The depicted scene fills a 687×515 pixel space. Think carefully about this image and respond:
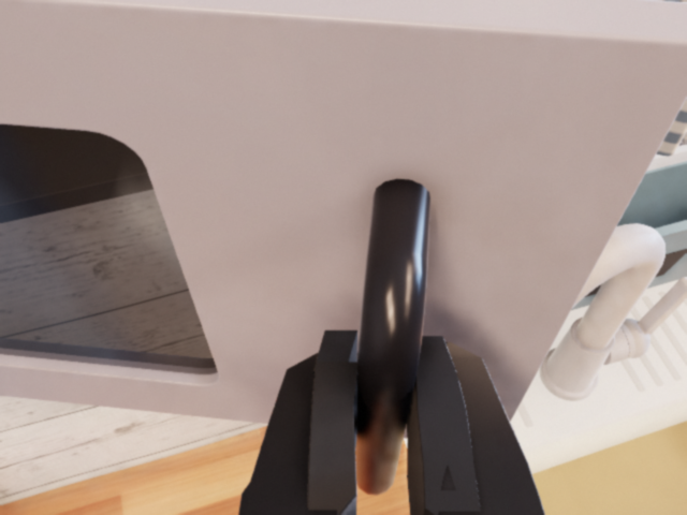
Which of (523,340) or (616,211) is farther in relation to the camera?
(523,340)

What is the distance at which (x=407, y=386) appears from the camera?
109mm

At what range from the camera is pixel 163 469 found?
1.796 feet

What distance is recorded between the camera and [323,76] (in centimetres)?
9.6

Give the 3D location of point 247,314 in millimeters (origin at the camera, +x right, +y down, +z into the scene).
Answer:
(-22, 13, 156)

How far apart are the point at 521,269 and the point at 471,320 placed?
0.022 metres

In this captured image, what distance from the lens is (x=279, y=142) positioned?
108mm

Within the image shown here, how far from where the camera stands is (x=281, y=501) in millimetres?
97

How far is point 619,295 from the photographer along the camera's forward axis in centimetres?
46.6

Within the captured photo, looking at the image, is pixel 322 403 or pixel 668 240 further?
pixel 668 240

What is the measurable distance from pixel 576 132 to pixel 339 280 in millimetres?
58

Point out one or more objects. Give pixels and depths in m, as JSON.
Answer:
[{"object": "tap lever", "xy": [633, 335], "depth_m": 0.554}]

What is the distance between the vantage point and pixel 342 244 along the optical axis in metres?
0.129

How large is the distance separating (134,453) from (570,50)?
51.5 centimetres

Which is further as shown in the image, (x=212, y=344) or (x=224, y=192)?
(x=212, y=344)

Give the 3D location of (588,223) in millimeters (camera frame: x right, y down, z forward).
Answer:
(43, -6, 116)

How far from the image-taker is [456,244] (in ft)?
0.410

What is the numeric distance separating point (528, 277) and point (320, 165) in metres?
0.049
